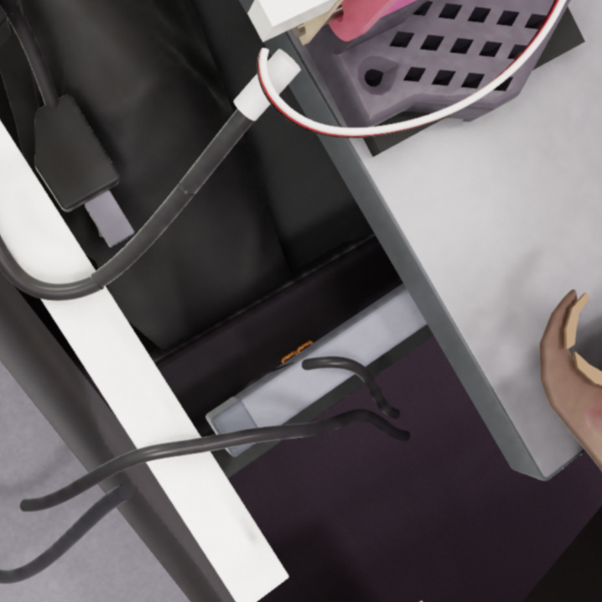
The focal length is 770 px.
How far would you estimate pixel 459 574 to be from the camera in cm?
104.4

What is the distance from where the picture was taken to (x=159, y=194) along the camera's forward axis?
0.269 m

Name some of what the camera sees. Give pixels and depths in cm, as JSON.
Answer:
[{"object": "cable connector", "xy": [79, 172], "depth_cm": 23.8}]

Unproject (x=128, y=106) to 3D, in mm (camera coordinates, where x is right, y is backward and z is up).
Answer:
(-56, -248, 63)

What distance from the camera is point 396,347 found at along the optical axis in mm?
355

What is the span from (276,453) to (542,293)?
2.535 ft

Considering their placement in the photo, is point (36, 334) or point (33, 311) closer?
point (36, 334)

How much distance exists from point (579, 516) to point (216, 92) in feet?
3.211

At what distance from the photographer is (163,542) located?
46.6 centimetres

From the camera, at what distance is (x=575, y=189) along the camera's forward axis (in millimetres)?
244

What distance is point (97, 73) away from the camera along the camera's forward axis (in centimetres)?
24.9

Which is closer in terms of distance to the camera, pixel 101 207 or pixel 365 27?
pixel 365 27

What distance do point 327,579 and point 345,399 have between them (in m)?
0.229

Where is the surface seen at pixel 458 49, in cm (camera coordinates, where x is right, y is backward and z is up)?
(4.6, -22.4, 7.4)

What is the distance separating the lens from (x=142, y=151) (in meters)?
0.258

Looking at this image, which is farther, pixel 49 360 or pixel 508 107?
pixel 49 360

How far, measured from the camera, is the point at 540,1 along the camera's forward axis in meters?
0.223

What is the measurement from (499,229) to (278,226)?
0.127 metres
